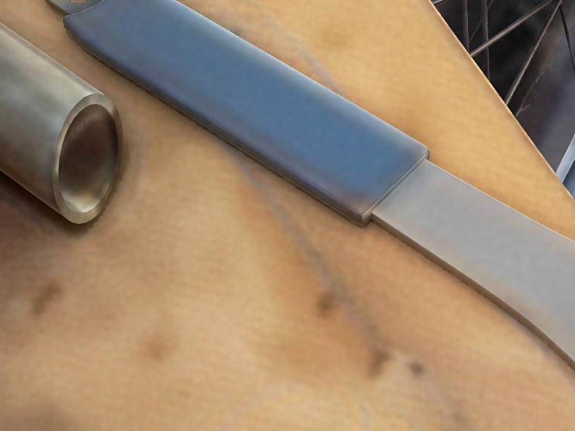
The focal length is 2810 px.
(1) How much distance separates the camera from point (558,251)?
Solution: 21.4 inches
(2) Depth of the metal pipe seen at (64,114) from the viewer?
Solution: 21.4 inches
(3) the depth at point (432,318)?
Solution: 21.2 inches
(4) From this vantage point, how far off is point (281,265)?
Solution: 21.6 inches
(5) If I drew a straight line from the metal pipe seen at (64,114) to point (558,251), how long would it be?
Solution: 3.9 inches
